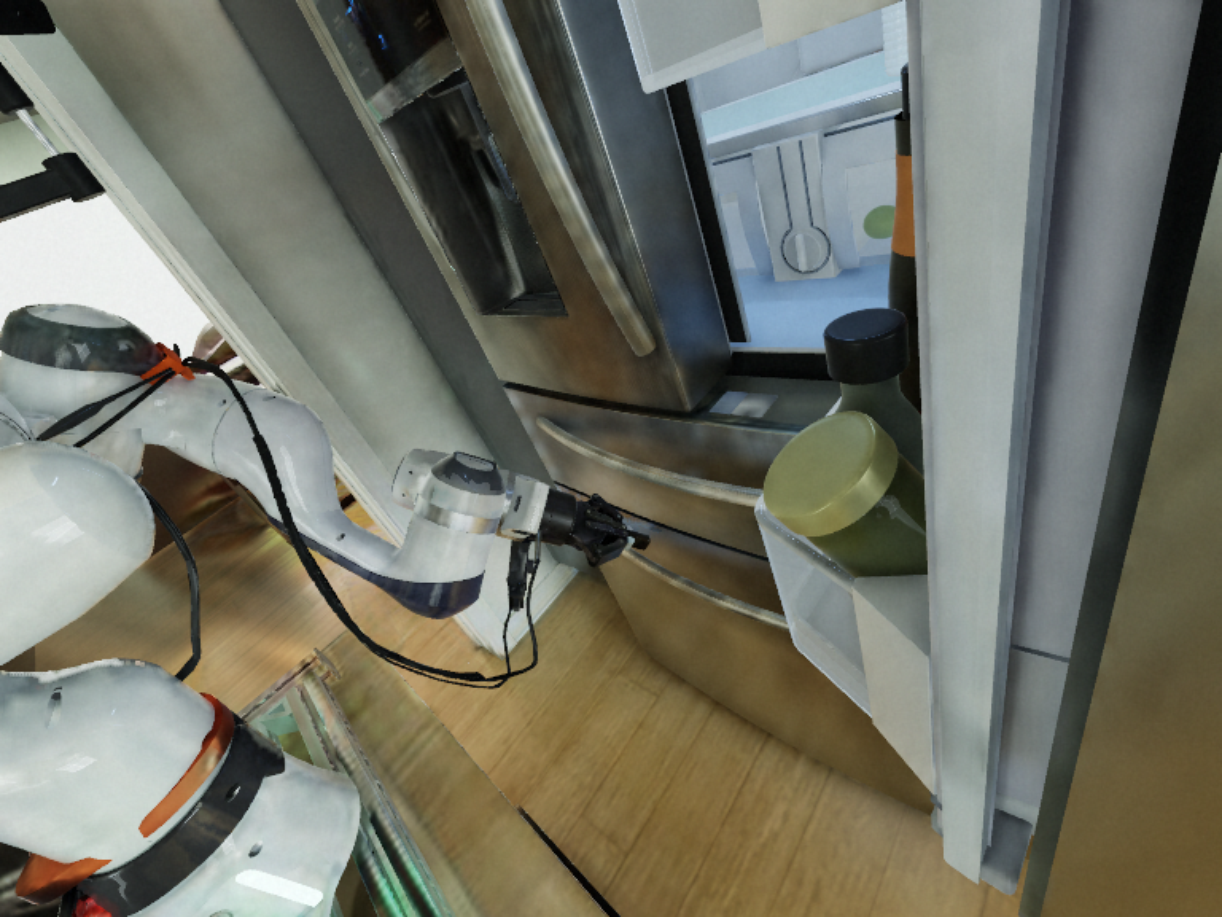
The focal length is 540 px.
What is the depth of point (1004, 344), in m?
0.090
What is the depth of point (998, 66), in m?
0.070
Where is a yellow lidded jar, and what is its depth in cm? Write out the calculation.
Pixel: (855, 483)
Endpoints: (821, 551), (901, 455)
Span in the image = sqrt((901 - 821)^2 + (551 - 455)^2) = 125 px
Real span: about 4.6 cm
Distance = focal length * real span / span in the image = 540 * 4.6 / 125 = 19.9 cm
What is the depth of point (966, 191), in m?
0.080
